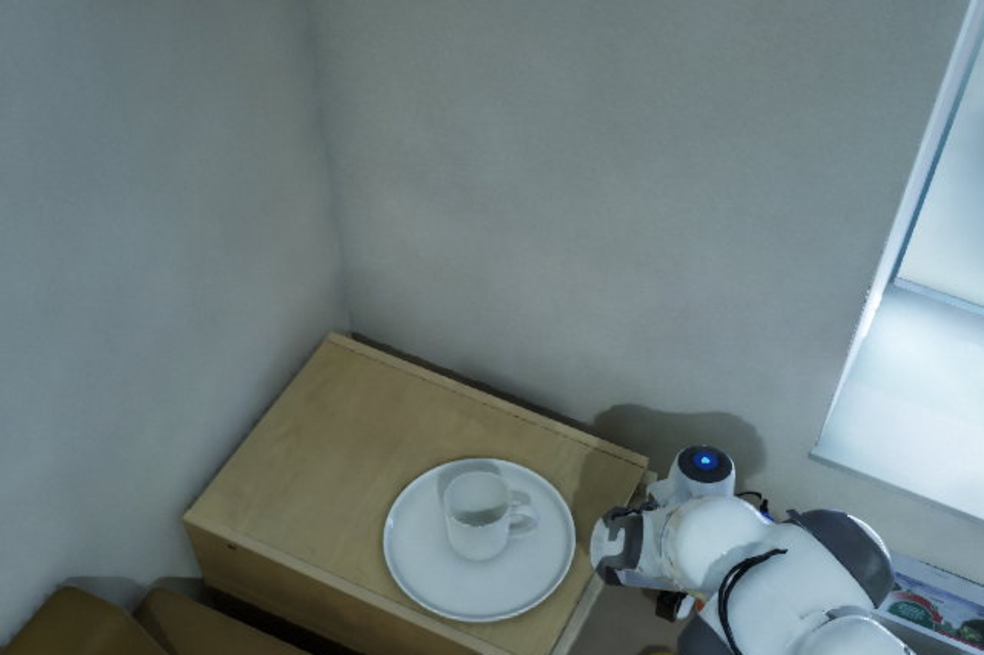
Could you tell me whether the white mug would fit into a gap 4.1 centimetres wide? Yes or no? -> no
